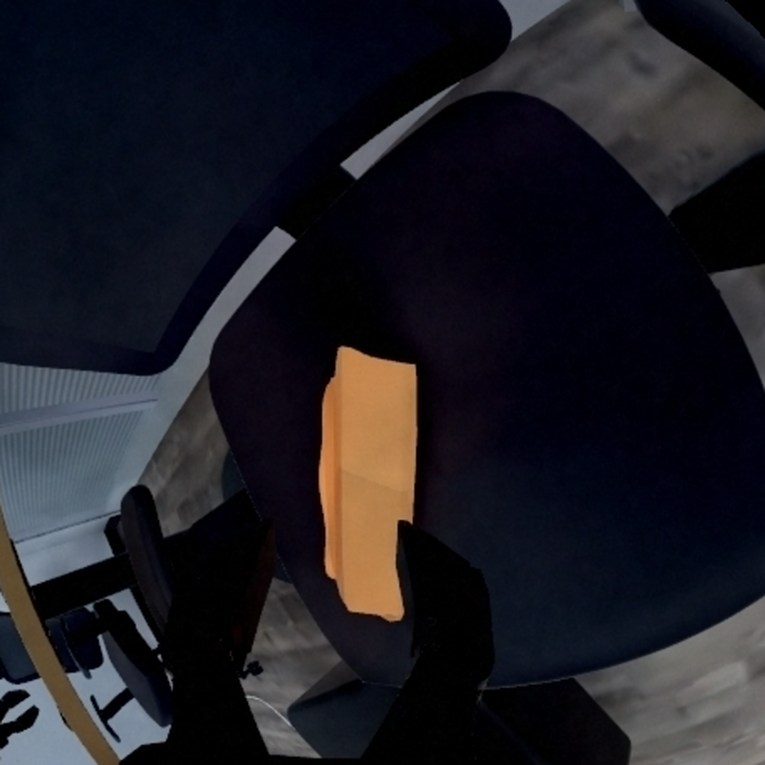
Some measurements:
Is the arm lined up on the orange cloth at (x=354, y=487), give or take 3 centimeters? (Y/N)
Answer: Y
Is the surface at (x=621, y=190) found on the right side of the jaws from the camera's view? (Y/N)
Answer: Y
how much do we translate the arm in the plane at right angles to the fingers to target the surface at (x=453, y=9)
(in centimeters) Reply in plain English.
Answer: Needs 6 centimeters right and 29 centimeters up to point at the surface at (x=453, y=9).
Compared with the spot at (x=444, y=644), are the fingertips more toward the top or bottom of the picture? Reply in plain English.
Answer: The fingertips are nearer the top of the picture than the spot at (x=444, y=644).
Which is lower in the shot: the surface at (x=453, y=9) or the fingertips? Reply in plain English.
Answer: In the shot, the fingertips appear lower than the surface at (x=453, y=9).
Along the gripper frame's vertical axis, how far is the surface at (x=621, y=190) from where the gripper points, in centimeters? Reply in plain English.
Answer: 20 centimeters up relative to the gripper axis.
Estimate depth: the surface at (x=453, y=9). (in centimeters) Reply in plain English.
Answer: The camera is 12 centimeters from the surface at (x=453, y=9).
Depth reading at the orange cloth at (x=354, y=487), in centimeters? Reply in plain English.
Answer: Looks like 29 centimeters.
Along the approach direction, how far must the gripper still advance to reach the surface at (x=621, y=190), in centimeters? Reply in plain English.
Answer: 4 centimeters along the approach axis.
